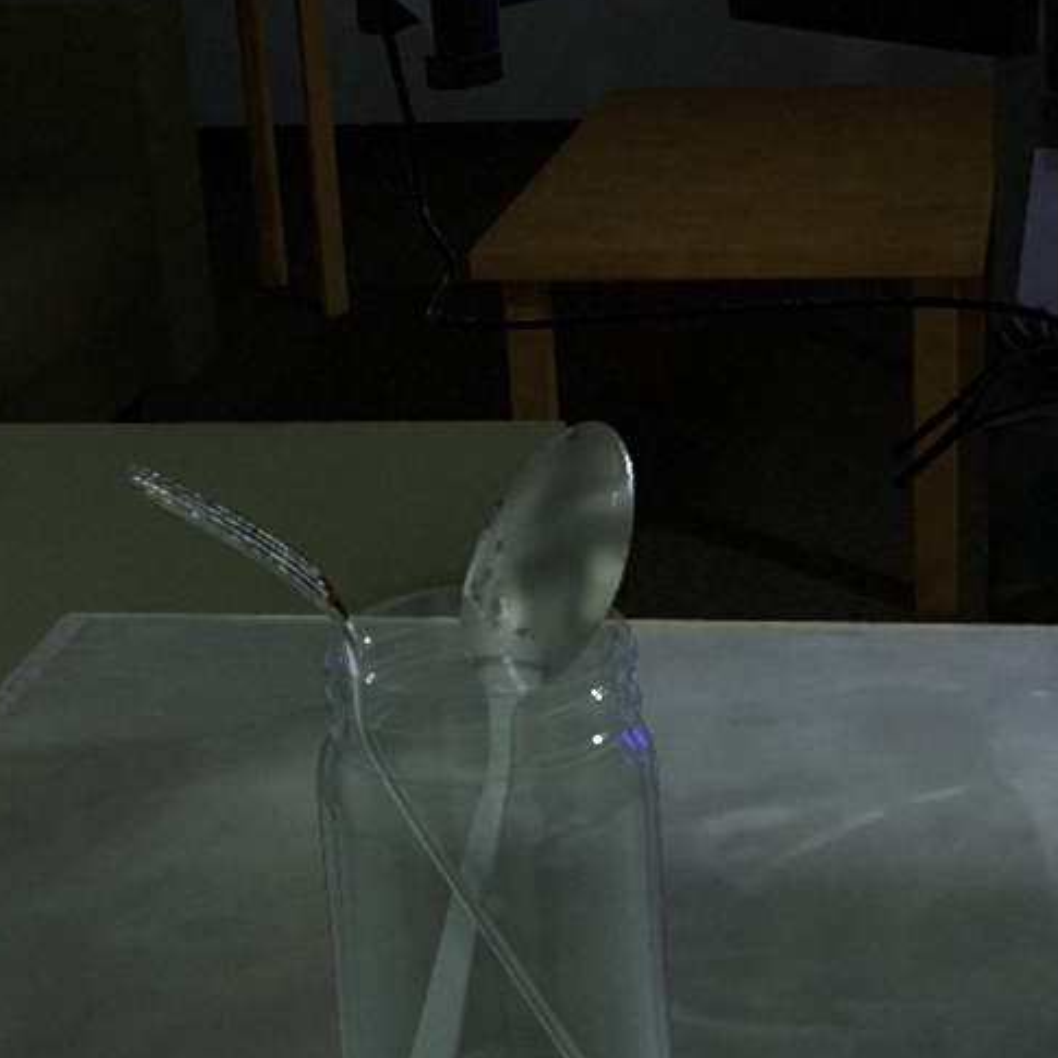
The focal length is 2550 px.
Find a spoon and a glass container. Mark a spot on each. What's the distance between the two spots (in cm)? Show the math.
Spoon: pixel (563, 555), depth ≈ 56.7 cm
Glass container: pixel (450, 1008), depth ≈ 55.1 cm
Gap across the image ≈ 10.1 cm
Depth gap = 56.7 - 55.1 = 1.6 cm
Distance = √(gap across the image² + depth gap²) = √(10.1² + 1.6²) = 10.2 cm
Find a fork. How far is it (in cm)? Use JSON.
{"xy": [306, 581], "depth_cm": 53.8}
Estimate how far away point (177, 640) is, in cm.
92.0
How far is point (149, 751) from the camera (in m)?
0.832
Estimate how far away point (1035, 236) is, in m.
1.463
